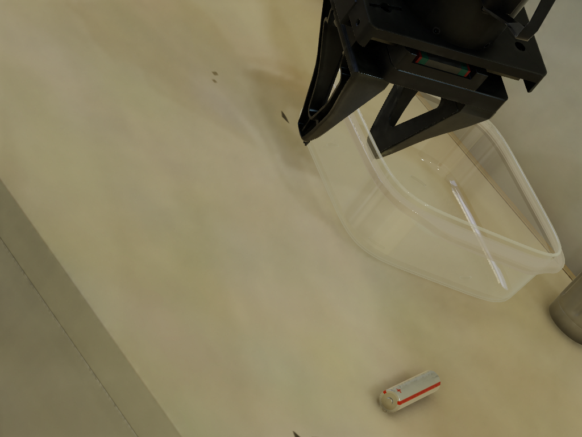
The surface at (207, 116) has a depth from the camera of 101.3 centimeters.
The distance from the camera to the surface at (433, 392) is 94.3 centimeters.
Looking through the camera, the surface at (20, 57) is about 93.9 centimeters away.
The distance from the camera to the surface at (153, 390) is 80.1 centimeters.
